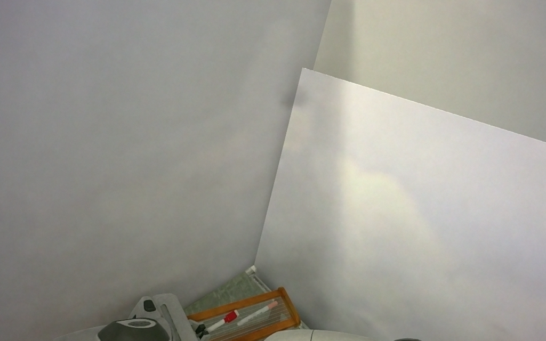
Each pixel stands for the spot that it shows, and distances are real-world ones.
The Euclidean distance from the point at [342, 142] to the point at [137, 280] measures 27 inches.
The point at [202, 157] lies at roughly 25 inches from the camera.
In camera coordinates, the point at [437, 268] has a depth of 25 inches.
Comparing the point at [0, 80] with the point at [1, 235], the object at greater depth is the point at [1, 235].
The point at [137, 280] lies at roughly 27 inches from the camera.
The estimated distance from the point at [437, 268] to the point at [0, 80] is 36 inches.
